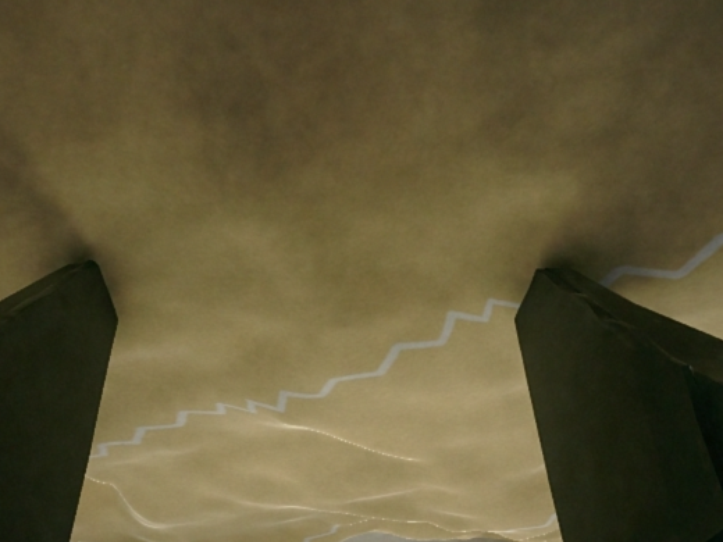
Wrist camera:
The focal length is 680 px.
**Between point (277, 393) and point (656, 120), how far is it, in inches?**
4.1 in

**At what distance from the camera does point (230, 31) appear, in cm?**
8.8 cm

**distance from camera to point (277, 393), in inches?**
6.5 in

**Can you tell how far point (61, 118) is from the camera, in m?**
0.102 m

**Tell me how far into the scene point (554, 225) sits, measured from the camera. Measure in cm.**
12.5 cm

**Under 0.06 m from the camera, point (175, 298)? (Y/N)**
N

